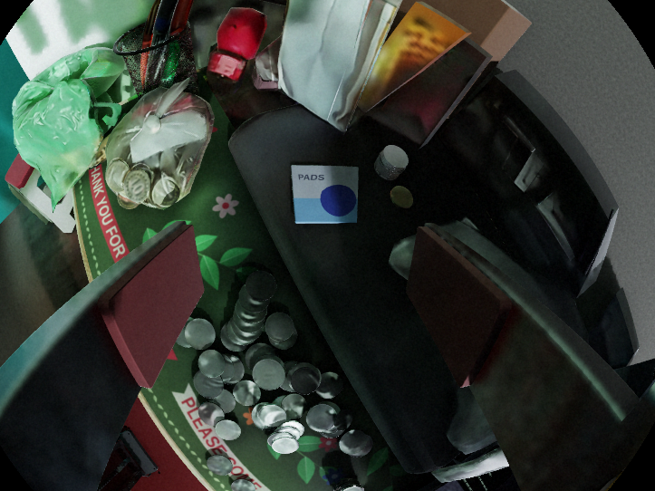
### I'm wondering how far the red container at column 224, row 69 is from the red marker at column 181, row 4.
My estimate is 3.8 inches.

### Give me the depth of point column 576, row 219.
It's roughly 6.9 inches from the lens.

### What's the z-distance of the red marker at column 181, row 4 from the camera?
I'd estimate 5.2 inches.

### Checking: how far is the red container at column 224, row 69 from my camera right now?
The red container at column 224, row 69 sits about 8.9 inches away.

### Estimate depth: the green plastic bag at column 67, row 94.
The green plastic bag at column 67, row 94 sits about 4.0 inches away.

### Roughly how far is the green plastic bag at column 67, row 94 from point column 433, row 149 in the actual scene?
The distance is about 13.9 inches.

